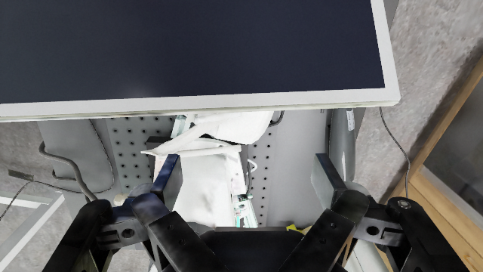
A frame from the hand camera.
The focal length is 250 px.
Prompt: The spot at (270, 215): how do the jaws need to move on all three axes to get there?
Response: Right: 6.3 cm; down: 32.6 cm; forward: 28.2 cm.

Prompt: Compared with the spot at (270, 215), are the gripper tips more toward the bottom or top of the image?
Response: Top.

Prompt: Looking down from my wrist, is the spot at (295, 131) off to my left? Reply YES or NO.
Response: NO.

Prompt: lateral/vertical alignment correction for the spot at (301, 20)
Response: Right: 3.0 cm; up: 8.6 cm.

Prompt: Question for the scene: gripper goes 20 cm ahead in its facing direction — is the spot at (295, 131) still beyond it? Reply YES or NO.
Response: YES.

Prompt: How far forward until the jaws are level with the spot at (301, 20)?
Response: 0.6 cm.

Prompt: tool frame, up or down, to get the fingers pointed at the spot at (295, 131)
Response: Down.

